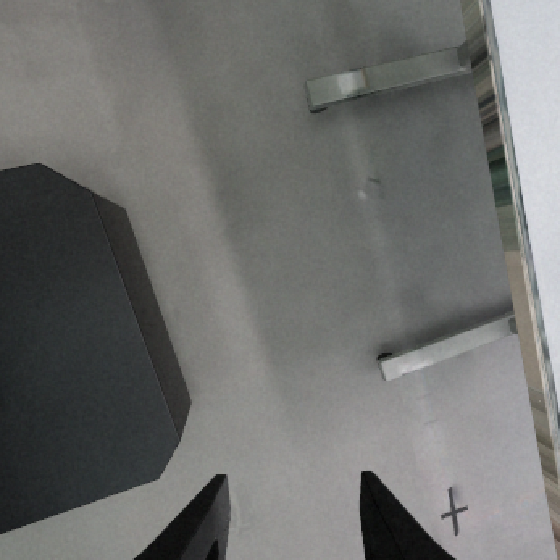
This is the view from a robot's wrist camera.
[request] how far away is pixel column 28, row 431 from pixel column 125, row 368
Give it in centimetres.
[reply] ~19.9 centimetres
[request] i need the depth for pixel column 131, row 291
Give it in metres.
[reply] Approximately 0.725 metres.
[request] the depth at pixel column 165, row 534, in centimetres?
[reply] Roughly 6.7 centimetres.
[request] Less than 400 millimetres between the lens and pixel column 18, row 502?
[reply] no
